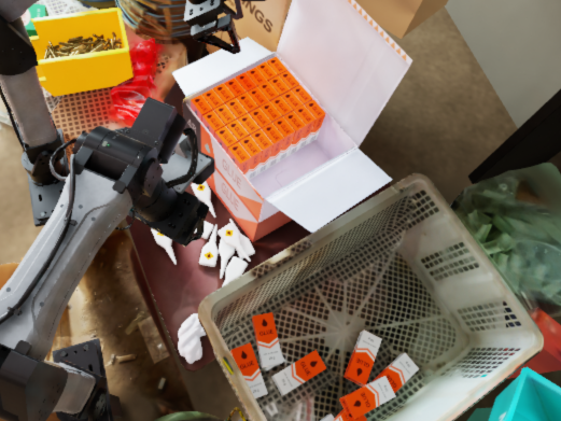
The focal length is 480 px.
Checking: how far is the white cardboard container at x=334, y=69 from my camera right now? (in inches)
32.7 inches
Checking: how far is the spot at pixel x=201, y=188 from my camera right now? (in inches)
39.8 inches
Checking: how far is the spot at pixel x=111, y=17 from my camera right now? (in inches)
46.1 inches
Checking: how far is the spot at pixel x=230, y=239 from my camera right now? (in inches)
37.8 inches
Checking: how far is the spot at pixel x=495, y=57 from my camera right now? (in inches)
62.2 inches
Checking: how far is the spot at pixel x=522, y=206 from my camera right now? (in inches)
41.0 inches
